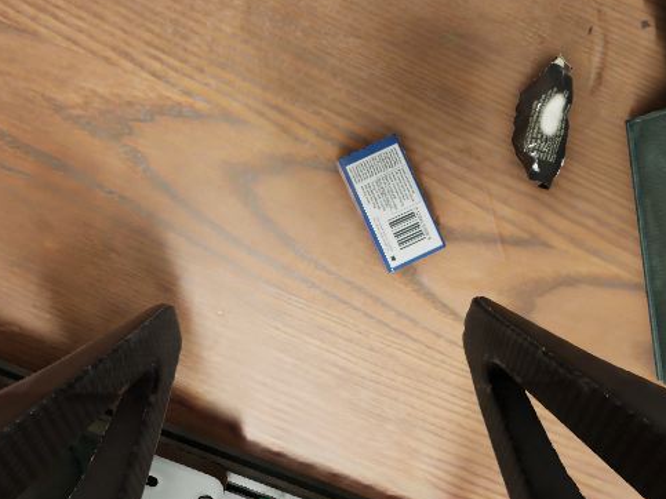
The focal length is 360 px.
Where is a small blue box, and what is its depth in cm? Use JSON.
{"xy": [392, 196], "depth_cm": 21.8}
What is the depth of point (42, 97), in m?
0.23
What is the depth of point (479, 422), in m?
0.25
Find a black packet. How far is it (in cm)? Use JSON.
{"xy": [537, 135], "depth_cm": 22.8}
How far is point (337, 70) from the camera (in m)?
0.24
